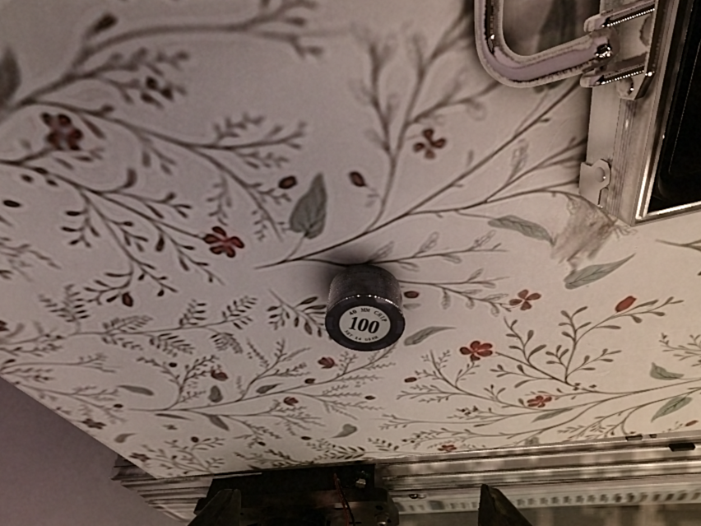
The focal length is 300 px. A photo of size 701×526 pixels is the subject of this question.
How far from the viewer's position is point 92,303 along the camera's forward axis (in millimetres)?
186

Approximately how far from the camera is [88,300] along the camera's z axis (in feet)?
0.607

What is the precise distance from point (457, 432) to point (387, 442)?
61mm

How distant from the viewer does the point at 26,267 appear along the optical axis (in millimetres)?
173

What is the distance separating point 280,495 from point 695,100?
1.278ft

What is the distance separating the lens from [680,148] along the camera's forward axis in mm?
103

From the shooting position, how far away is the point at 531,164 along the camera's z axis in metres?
0.124

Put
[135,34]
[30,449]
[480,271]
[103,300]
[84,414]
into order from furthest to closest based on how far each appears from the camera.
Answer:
1. [30,449]
2. [84,414]
3. [103,300]
4. [480,271]
5. [135,34]

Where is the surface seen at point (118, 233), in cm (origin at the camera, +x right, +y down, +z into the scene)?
(-11.8, -1.5, 15.6)

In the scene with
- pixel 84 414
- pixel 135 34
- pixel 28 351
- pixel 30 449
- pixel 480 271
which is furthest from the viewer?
pixel 30 449

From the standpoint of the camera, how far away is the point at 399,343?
19.0 centimetres

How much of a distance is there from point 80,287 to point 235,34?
0.167 metres

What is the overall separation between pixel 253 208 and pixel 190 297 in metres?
0.075

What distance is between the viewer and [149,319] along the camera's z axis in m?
0.191

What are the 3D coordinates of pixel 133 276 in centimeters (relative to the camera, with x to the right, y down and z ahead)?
(-12.1, 0.8, 17.2)

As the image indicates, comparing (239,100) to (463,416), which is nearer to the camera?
(239,100)

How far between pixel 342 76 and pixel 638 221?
0.380 ft

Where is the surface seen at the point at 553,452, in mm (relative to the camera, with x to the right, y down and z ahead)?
(183, 170, 266)

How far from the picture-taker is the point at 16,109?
0.125 metres

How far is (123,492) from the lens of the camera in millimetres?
359

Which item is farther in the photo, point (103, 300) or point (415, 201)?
point (103, 300)

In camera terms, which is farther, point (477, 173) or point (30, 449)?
point (30, 449)

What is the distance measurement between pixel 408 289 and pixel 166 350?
168 millimetres
